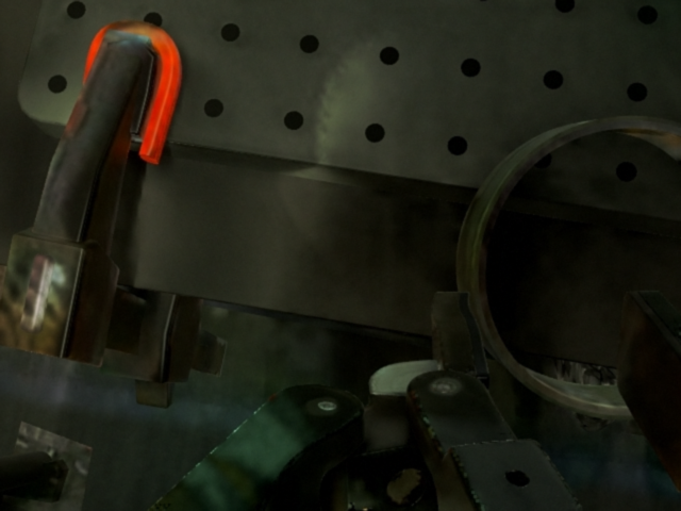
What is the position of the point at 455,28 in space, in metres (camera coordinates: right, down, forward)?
(0.036, -0.071, 0.256)

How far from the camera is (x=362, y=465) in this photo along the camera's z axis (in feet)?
0.382

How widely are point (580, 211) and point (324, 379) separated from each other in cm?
86.5

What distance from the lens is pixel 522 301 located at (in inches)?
9.97

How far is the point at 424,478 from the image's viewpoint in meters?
0.121

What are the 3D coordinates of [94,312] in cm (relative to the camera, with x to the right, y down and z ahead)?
(-6.8, 1.6, 22.6)

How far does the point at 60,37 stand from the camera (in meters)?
0.262

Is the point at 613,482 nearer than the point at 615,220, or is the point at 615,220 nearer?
the point at 615,220

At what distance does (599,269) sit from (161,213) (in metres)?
0.139

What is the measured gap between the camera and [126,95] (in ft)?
0.782

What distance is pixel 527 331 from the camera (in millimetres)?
252

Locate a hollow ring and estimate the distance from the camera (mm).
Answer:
(578, 399), 230 mm

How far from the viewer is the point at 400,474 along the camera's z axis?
0.412ft

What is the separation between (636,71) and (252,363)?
0.895 m

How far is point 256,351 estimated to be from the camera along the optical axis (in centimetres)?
110.0

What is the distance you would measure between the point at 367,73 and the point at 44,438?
3.208ft

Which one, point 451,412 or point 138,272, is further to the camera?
point 138,272

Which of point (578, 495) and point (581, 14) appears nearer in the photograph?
point (581, 14)
